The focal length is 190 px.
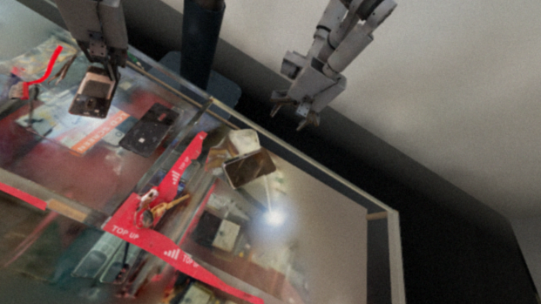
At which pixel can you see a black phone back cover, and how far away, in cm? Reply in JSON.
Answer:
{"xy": [145, 133], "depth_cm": 51.4}

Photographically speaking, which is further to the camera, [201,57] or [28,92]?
[201,57]

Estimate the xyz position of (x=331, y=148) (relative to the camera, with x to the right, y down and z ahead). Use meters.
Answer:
(0.607, -0.038, 1.934)

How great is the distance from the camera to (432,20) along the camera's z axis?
1.366m

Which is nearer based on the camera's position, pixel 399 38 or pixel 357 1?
pixel 357 1

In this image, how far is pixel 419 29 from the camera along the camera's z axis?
1.425 m

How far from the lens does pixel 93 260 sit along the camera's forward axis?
0.481 metres

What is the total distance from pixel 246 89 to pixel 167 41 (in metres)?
0.748

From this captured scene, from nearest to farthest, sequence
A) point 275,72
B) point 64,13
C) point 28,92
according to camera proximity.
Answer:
1. point 64,13
2. point 28,92
3. point 275,72

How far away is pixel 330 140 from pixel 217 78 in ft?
4.029

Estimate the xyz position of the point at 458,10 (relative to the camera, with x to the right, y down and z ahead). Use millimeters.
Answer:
(1247, -942, 1288)

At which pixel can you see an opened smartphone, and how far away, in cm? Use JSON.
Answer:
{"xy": [98, 96], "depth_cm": 49.8}

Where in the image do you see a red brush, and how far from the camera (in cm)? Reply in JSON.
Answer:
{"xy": [23, 93], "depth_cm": 43.2}

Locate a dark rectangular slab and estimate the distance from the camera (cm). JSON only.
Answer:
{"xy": [240, 169], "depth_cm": 58.1}

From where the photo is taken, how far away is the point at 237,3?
5.326ft

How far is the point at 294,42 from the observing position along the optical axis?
68.68 inches

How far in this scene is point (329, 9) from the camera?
54.5 centimetres

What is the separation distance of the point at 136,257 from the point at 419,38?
210.0 centimetres

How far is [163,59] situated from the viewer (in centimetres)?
122.4

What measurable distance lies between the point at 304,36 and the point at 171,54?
3.585 ft

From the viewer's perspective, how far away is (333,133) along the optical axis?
203.9 centimetres
